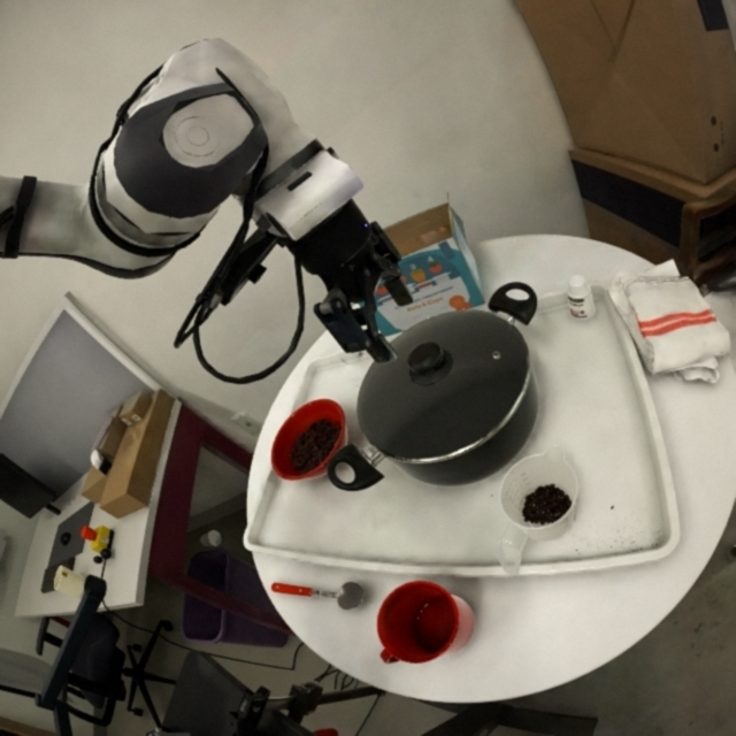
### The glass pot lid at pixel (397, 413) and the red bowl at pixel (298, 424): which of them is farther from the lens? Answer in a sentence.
I'd go with the red bowl.

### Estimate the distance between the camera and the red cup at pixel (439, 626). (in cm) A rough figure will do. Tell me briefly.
Looks like 35 centimetres.

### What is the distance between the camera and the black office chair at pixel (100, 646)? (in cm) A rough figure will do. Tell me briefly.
Estimated at 93 centimetres.

